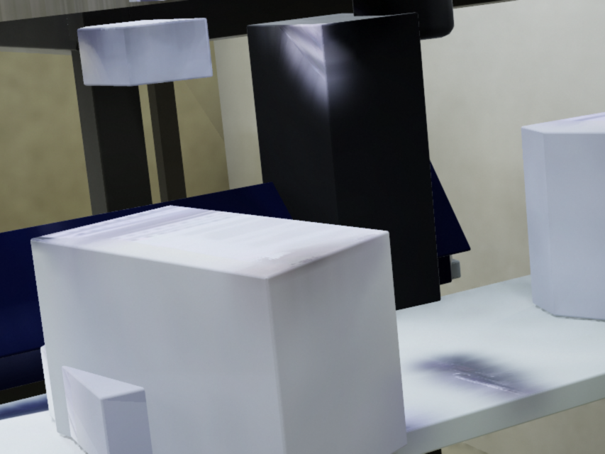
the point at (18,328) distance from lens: 883 mm.
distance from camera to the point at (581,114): 2131 mm.
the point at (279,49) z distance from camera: 973 mm.
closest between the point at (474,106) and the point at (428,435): The point at (428,435).
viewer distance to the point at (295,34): 951 mm.
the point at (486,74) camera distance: 2323 mm.
